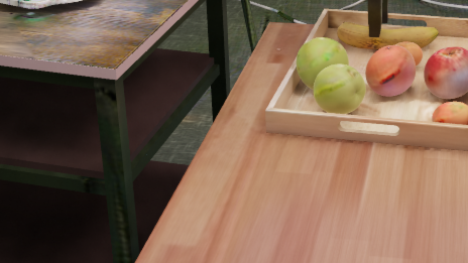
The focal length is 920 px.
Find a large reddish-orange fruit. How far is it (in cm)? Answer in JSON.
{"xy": [387, 73], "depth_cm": 135.5}
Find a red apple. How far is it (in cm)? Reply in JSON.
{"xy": [452, 71], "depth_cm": 134.3}
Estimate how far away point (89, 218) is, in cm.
166.7
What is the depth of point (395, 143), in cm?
125.8
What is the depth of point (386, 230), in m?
1.070
